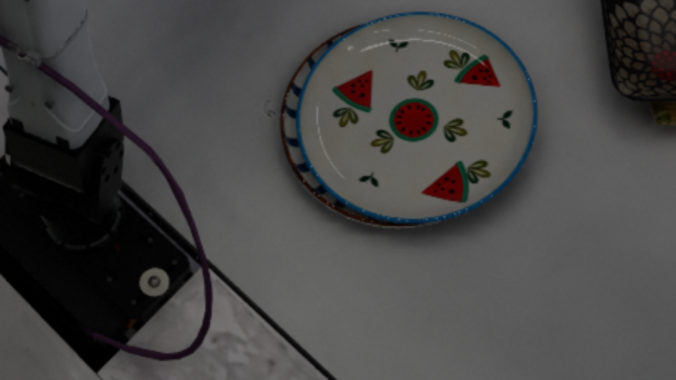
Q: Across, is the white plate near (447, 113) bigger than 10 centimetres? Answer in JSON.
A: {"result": true}
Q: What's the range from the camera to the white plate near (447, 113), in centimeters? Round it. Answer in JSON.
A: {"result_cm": 91}
